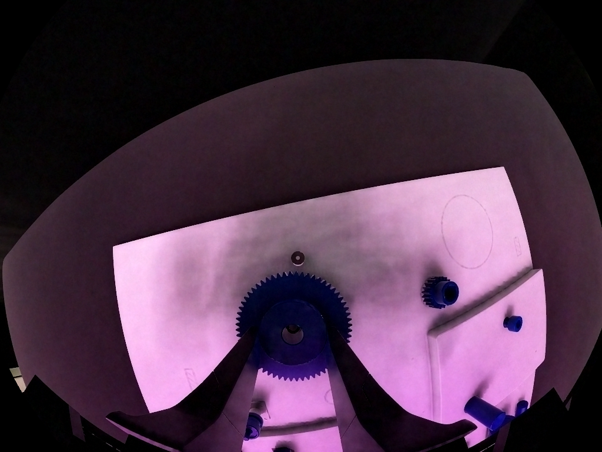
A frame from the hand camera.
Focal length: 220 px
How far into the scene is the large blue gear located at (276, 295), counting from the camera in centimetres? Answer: About 11.2cm
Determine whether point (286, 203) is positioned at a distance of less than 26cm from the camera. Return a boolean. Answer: True
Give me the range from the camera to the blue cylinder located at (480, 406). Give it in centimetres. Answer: About 8.8cm
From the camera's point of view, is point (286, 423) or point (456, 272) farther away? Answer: Point (456, 272)
